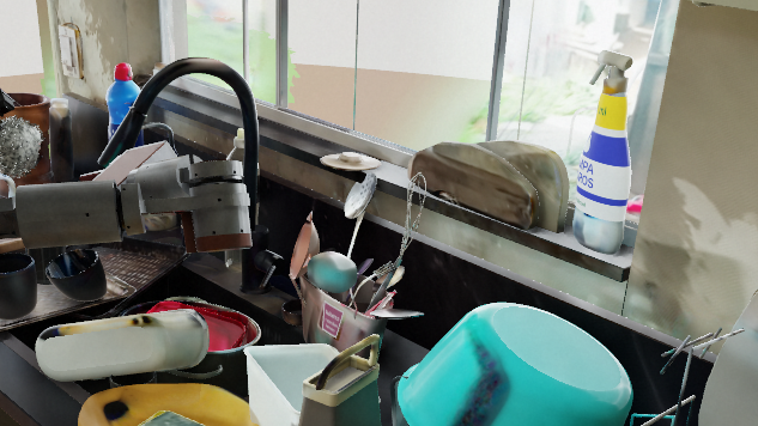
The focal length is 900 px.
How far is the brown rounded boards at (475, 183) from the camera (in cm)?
131.4
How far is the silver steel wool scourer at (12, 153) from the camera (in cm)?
124.7
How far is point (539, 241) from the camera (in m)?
1.234
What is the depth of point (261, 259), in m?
1.519
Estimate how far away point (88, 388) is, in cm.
150.0
